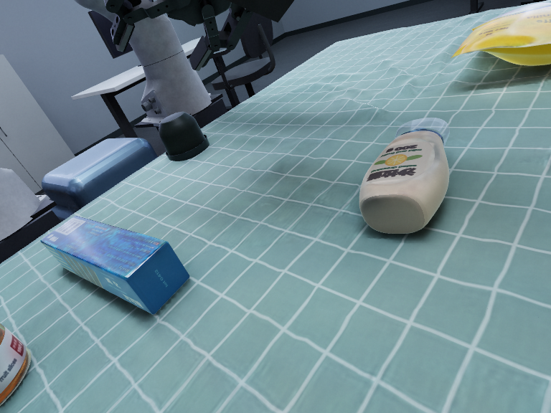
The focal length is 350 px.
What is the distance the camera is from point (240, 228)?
1.292 feet

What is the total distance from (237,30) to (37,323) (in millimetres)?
390

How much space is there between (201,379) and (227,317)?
0.05 meters

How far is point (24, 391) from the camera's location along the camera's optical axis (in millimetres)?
298

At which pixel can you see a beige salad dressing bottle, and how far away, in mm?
(420, 181), 286 mm

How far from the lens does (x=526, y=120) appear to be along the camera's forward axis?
38.6cm

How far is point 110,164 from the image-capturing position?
78.1cm

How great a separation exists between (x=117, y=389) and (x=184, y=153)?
42.6 centimetres

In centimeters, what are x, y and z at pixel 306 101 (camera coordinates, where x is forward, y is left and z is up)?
(68.8, -6.2, 20.8)

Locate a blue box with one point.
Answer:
(144, 284)

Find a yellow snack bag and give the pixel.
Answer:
(529, 43)

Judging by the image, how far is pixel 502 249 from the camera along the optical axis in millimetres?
259

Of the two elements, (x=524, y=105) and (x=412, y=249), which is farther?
(x=524, y=105)

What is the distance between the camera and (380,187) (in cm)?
29.6

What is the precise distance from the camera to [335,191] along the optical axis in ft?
1.29

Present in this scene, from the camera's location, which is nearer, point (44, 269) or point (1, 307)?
point (1, 307)

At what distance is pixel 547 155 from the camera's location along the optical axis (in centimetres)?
32.1

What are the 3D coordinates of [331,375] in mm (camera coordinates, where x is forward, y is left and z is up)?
(223, -36, -108)

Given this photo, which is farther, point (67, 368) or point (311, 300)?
point (67, 368)

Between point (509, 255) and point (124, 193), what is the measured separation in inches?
21.38
